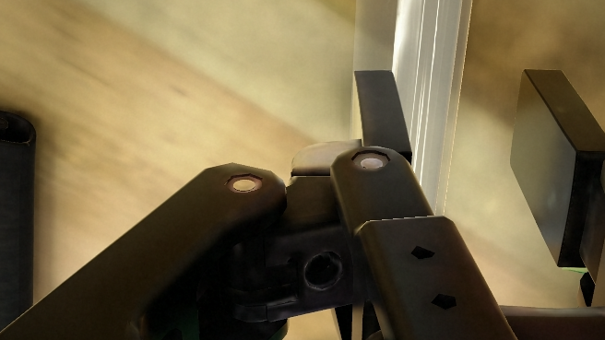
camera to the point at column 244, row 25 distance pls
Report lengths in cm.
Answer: 16.8 cm.
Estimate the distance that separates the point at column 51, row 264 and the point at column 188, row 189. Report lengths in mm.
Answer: 100 mm.
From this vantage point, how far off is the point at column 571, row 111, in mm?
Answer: 147 mm.
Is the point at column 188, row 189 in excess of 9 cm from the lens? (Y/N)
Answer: Y.
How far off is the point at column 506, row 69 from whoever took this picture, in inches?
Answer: 6.9 in.
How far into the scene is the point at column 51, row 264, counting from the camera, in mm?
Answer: 204 mm.
